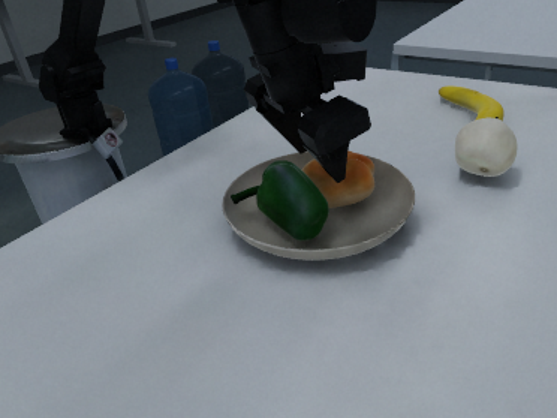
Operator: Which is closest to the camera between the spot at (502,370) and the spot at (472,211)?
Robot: The spot at (502,370).
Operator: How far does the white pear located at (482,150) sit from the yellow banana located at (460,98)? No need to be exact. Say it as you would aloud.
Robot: Twenty-seven centimetres.
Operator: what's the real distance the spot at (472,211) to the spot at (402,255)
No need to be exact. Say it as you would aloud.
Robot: Twelve centimetres.
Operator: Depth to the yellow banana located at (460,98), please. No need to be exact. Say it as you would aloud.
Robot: Seventy-nine centimetres.
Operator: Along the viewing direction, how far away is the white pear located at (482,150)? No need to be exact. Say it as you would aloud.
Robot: Fifty-six centimetres.
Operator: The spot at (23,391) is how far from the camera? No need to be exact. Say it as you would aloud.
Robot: Thirty-nine centimetres.
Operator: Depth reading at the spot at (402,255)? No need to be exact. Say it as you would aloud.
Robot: Forty-nine centimetres.
